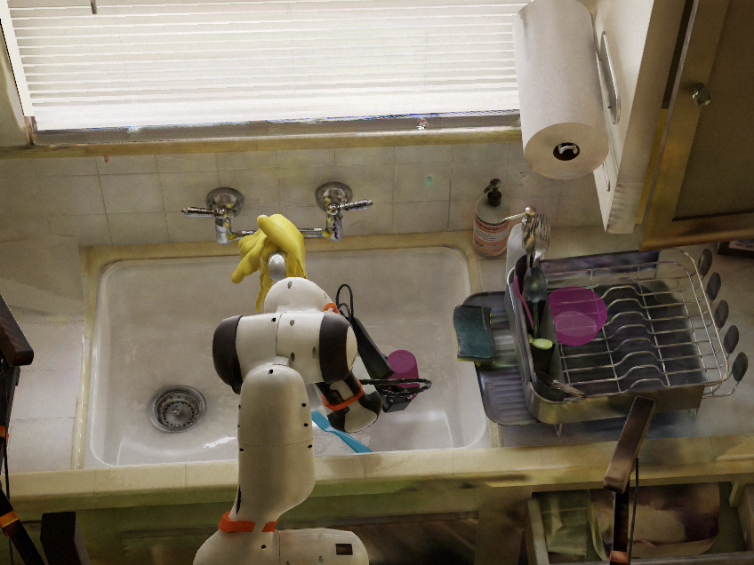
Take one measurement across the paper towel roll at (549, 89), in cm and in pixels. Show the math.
Real size ≈ 13.0 cm
Opposite edges: (518, 93), (600, 84)
Size in pixels = sqrt((600 - 518)^2 + (93 - 84)^2) = 82 px
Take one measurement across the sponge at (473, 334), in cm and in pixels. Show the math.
Real size ≈ 6.6 cm
Opposite edges: (456, 334), (492, 334)
Size in pixels = 492 - 456 = 36 px
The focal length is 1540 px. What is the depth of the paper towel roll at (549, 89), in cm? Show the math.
Distance from the camera = focal length * real size / size in pixels = 1540 * 13.0 / 82 = 244.1 cm
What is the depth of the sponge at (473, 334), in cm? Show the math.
Distance from the camera = focal length * real size / size in pixels = 1540 * 6.6 / 36 = 282.3 cm
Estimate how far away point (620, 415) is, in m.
2.712
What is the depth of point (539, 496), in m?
2.792
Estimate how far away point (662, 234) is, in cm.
256.4
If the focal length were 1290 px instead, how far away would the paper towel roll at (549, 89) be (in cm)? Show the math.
Distance from the camera = focal length * real size / size in pixels = 1290 * 13.0 / 82 = 204.5 cm
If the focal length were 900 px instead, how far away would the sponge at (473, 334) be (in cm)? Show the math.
Distance from the camera = focal length * real size / size in pixels = 900 * 6.6 / 36 = 165.0 cm
